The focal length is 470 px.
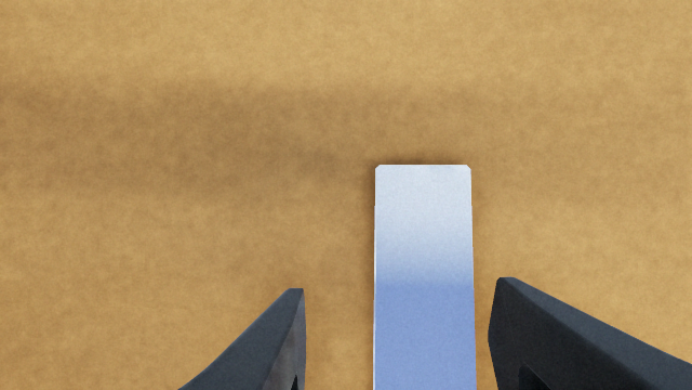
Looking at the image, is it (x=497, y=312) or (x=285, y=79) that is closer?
(x=497, y=312)

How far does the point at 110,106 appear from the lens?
119 millimetres

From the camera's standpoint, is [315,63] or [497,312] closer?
[497,312]

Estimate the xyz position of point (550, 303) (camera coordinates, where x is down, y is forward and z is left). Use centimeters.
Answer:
(1.5, 6.5, -2.8)

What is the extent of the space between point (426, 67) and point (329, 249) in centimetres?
5.0

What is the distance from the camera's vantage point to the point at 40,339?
114 millimetres

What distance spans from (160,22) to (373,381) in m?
0.102

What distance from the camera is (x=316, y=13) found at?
118mm

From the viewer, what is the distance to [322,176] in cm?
11.4

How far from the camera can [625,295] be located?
0.356 feet

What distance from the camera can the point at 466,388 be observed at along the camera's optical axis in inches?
4.18

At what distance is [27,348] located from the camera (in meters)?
0.114

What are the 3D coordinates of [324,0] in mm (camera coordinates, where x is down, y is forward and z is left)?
(-49, 118, 5)

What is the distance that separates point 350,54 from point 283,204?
4.0cm

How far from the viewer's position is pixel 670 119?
0.111 m

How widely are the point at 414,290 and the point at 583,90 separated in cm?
6.3

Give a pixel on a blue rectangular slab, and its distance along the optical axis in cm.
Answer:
(417, 296), 10.8 cm
